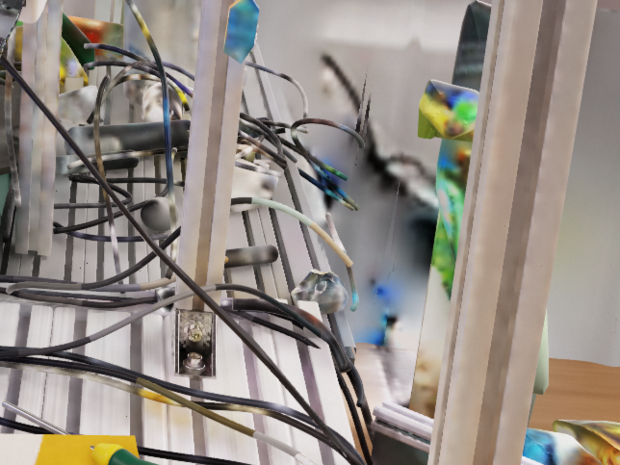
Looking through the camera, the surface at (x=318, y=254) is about 1.440 meters away.
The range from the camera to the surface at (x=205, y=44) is 1.031 meters.
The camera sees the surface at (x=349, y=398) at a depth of 1.139 meters.
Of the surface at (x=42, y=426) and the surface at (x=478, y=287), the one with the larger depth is the surface at (x=42, y=426).
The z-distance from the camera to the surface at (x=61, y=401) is 1.028 meters.
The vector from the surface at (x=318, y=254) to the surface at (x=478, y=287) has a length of 0.854 meters.
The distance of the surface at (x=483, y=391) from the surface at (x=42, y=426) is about 0.421 meters.
